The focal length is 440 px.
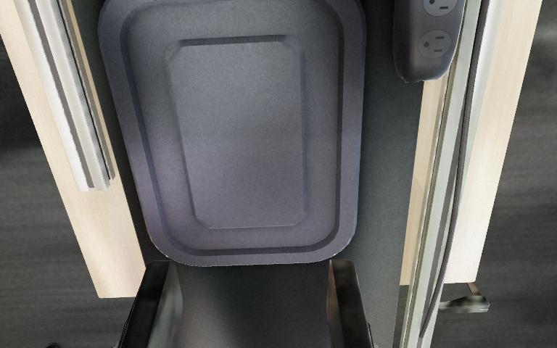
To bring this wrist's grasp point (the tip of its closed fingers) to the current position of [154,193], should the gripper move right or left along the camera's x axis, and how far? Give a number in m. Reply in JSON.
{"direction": "left", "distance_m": 0.153}

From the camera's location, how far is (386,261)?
0.651 m

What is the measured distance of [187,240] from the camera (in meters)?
0.617

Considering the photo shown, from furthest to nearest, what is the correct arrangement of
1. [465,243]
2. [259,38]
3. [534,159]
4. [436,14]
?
[534,159]
[465,243]
[259,38]
[436,14]

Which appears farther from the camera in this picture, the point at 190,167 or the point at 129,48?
the point at 190,167

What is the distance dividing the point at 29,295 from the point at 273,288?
150.1 cm

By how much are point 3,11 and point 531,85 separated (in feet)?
4.389

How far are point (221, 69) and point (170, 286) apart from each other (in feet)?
1.301

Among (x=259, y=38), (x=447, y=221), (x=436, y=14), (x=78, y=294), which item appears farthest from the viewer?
(x=78, y=294)

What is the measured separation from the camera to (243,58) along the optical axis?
0.478 metres

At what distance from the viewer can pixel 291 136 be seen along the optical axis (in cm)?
52.6

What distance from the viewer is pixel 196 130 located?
52.2 cm

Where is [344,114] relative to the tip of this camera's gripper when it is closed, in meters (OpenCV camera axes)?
(0.084, -0.099, 0.381)

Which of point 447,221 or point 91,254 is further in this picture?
point 91,254

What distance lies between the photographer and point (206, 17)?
0.461m

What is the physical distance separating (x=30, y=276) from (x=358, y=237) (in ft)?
5.120

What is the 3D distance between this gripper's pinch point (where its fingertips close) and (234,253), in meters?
0.503

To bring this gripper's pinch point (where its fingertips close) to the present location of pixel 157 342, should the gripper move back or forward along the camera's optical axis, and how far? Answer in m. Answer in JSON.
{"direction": "back", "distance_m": 0.024}

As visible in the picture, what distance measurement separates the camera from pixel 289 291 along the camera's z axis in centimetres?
68.3

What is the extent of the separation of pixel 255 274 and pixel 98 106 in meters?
0.327

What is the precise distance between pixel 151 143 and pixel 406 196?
34.2 cm

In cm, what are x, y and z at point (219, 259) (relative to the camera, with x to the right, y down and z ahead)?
(-8.4, 12.2, 62.4)

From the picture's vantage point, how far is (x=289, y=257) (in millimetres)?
622

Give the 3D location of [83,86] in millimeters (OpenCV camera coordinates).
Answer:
(-231, -103, 516)

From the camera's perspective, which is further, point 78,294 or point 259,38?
point 78,294

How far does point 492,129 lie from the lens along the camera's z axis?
560 mm

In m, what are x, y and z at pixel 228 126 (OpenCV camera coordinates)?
(-0.060, -0.057, 0.520)
